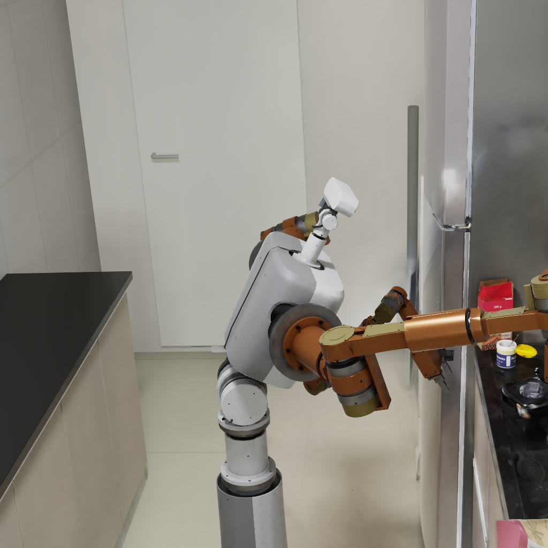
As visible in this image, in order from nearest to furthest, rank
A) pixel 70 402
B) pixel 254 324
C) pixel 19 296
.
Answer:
pixel 254 324
pixel 70 402
pixel 19 296

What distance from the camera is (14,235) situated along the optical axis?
3673 millimetres

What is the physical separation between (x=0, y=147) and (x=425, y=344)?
223.5 cm

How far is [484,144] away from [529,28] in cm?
31.2

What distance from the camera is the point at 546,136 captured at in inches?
102.45

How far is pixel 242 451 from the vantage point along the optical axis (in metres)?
2.38

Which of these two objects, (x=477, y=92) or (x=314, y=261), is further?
(x=477, y=92)

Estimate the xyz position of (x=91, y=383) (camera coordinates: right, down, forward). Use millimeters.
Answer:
(-565, 338, 3103)

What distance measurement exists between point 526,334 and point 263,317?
3.220ft

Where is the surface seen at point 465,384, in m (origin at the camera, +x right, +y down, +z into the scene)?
(0.552, 0.318, 2.888)

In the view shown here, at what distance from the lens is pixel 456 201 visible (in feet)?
8.83

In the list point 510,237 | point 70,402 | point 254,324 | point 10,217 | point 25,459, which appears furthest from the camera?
point 10,217

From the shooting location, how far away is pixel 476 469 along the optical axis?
2.90 meters

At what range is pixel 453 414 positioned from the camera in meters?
2.93

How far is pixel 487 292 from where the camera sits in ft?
8.89

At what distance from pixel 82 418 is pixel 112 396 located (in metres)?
0.33

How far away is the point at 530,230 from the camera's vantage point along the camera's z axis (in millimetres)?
2699

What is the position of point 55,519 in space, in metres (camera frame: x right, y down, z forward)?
(-0.597, 0.674, 2.750)

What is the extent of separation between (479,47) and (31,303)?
1.67 meters

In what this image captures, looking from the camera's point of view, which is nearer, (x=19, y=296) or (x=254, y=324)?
(x=254, y=324)

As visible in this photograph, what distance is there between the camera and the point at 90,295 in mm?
3346

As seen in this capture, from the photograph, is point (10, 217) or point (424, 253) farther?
point (10, 217)

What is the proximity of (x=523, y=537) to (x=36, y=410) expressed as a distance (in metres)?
1.33
